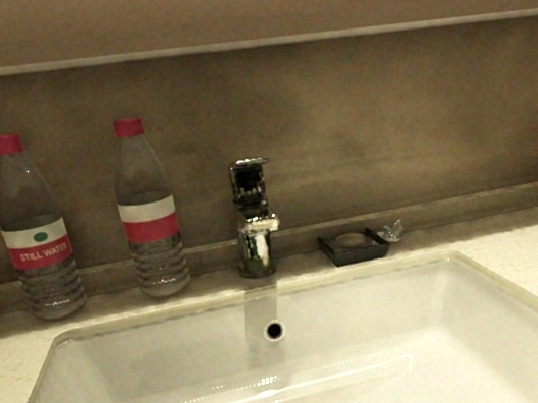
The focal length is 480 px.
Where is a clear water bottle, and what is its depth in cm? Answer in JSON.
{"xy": [24, 236], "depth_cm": 52.2}
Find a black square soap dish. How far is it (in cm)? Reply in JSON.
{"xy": [367, 252], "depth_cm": 62.4}
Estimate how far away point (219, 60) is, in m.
0.587
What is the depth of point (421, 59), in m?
0.650
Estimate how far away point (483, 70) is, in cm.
67.8
